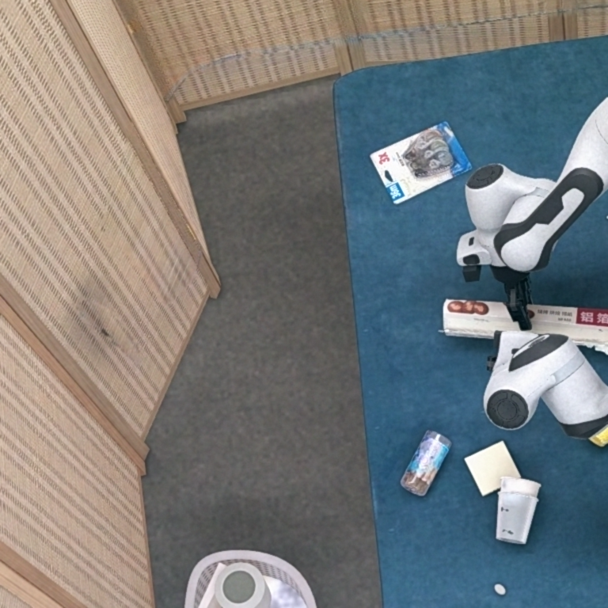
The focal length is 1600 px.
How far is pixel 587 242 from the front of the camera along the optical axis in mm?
3100

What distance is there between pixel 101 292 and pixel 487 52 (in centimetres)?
94.4

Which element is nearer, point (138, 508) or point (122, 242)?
point (122, 242)

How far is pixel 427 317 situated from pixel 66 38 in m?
0.861

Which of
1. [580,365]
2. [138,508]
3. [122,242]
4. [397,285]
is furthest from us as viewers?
[138,508]

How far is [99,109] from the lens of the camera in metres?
3.093

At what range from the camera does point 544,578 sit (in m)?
2.861

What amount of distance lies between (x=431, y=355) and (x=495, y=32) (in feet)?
3.948

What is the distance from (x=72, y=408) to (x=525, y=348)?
1.087m

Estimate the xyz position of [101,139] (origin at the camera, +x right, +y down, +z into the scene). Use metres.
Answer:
(-0.397, -0.322, 3.141)

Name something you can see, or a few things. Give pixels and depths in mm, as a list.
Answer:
- clear jar [421,469]: 2922 mm
- white paper cup [511,514]: 2852 mm

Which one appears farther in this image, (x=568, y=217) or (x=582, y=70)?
(x=582, y=70)

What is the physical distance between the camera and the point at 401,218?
125.36 inches

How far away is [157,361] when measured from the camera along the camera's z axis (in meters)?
3.769

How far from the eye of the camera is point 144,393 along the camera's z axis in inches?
147.78

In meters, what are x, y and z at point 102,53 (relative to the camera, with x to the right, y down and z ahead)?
(-0.395, -0.492, 3.142)

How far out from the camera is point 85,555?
3159 mm

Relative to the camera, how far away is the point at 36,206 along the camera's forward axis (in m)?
2.960
